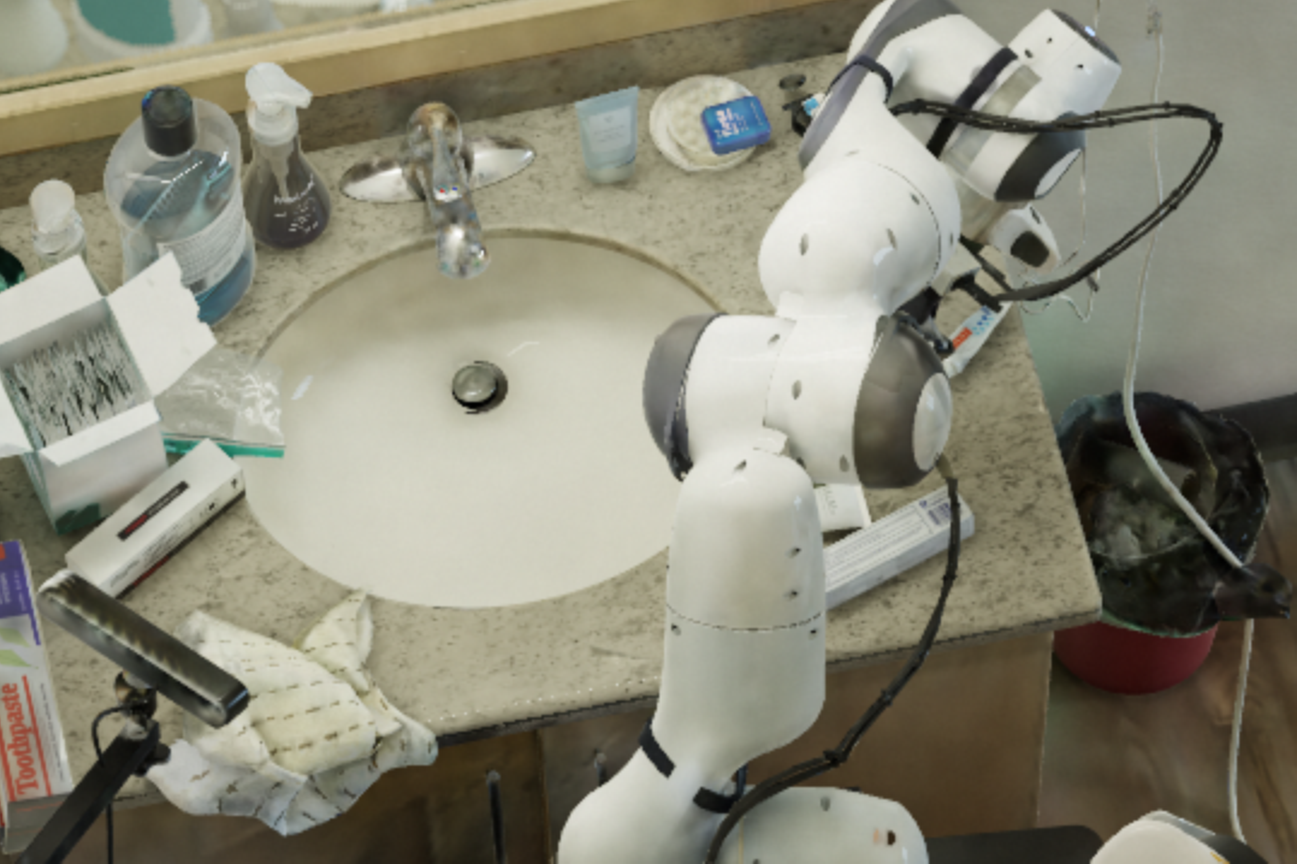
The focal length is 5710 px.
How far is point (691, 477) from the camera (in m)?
3.899
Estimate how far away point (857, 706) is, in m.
4.586
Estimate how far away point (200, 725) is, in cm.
438.9
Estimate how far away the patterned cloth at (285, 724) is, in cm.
443.1
